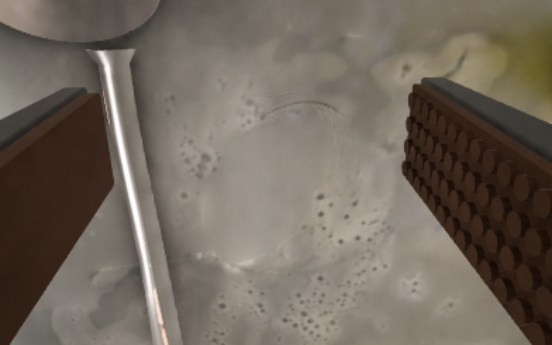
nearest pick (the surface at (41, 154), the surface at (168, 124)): surface at (41, 154)
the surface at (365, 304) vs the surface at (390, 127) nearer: surface at (390, 127)
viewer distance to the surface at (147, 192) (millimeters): 259
